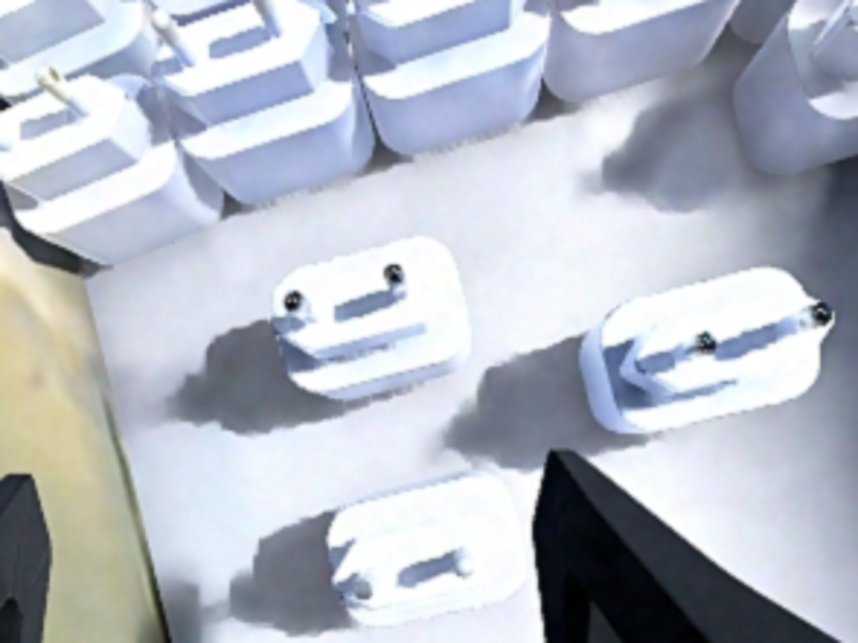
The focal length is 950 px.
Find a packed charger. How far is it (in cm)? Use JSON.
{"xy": [239, 97], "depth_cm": 19.5}
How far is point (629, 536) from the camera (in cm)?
8.9
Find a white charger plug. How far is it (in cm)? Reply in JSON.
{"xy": [379, 312], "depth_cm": 18.3}
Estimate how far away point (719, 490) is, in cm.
23.0
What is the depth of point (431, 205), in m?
0.240
